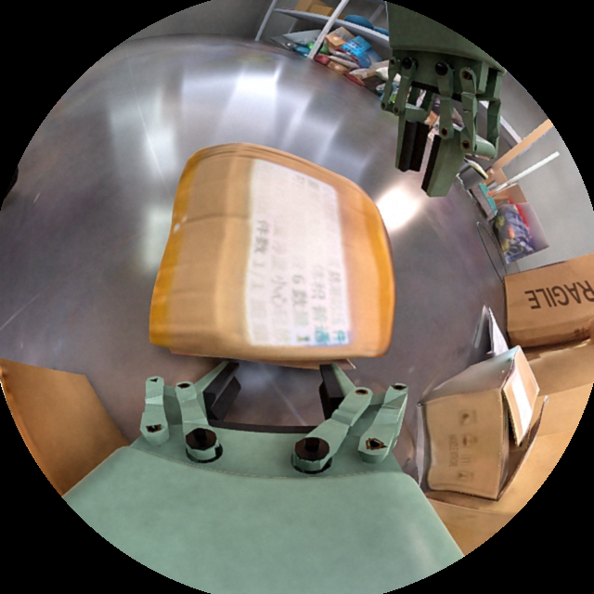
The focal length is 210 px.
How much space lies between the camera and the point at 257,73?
1.644 ft

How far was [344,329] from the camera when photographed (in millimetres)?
135

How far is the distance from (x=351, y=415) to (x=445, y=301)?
393mm

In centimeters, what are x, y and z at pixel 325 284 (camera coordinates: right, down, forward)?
(1.8, -0.8, 13.3)

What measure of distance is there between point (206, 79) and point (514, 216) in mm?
1718

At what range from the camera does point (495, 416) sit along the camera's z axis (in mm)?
140

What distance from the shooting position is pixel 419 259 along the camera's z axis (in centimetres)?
35.3

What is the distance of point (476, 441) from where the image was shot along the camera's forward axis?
0.492 ft

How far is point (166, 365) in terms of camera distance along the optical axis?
15.5cm

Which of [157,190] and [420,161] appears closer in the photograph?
[420,161]

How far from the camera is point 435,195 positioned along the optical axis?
5.15 inches

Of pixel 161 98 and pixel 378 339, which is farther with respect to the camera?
pixel 161 98

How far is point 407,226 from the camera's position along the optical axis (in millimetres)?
379

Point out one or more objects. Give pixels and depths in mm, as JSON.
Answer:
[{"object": "small cardboard box", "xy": [498, 405], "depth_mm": 140}, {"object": "parcel box", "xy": [226, 269], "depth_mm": 108}]

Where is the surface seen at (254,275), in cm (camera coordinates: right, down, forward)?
(-2.3, -1.2, 11.3)

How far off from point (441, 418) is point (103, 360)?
0.387m

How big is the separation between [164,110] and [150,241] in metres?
0.356
